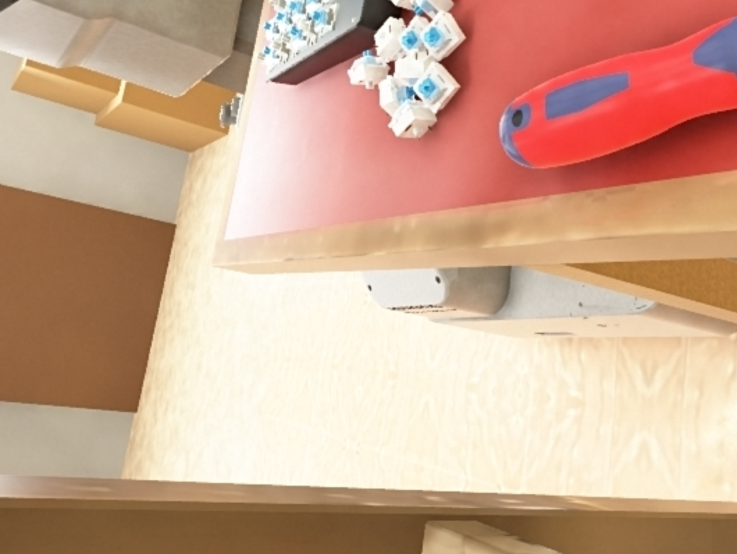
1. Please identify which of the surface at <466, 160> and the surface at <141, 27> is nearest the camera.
the surface at <466, 160>
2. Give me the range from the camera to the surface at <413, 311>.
46.2 inches
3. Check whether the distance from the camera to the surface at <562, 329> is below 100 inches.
yes
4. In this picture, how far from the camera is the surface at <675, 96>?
7.3 inches
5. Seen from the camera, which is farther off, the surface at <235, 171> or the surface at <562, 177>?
the surface at <235, 171>
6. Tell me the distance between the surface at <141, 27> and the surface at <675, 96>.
23.1 inches
